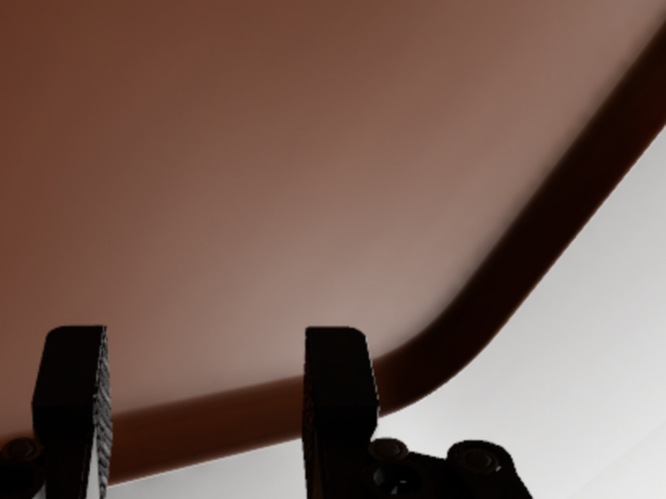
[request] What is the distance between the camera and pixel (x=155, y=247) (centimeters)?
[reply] ~28.6 cm
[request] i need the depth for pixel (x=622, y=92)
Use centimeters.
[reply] ~36.4 cm
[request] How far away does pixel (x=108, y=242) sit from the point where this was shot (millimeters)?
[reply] ~273 mm
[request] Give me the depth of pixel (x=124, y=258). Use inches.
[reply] ~11.1 in
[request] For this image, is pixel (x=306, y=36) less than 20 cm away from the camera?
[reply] no
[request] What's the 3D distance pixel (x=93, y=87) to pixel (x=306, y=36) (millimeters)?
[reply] ~49 mm
